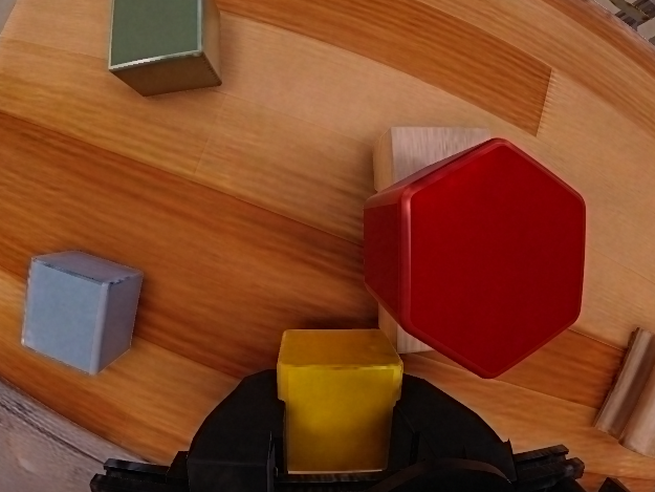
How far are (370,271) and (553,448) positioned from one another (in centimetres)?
6.0

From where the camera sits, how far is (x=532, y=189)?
0.065 metres

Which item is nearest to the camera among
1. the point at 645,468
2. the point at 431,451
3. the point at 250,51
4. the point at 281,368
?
the point at 431,451

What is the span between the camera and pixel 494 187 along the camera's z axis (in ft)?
0.212

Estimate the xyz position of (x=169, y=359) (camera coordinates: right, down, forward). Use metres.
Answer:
(-0.056, 0.040, 0.135)

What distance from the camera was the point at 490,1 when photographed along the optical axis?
13.3 centimetres

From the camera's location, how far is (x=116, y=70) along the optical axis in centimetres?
10.0

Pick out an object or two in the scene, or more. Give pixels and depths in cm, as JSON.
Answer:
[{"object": "blue block", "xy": [58, 325], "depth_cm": 10.2}, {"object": "natural wood block", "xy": [646, 399], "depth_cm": 12.4}, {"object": "yellow block", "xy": [364, 382], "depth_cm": 8.9}, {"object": "green block", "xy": [159, 47], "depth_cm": 9.9}, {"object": "red block", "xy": [464, 235], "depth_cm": 6.5}]

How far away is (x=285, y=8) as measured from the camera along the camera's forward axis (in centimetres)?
12.9

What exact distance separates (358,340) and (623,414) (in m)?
0.132

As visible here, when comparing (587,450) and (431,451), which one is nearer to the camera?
(431,451)

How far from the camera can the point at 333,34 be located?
0.131m

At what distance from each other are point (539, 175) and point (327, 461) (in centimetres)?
7.8

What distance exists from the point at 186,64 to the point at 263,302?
0.260ft

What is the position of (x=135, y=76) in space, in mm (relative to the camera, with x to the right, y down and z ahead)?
(-57, -51, 107)

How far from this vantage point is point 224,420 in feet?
0.257

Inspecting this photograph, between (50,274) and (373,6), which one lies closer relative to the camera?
(50,274)

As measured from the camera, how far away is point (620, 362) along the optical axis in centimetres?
14.6
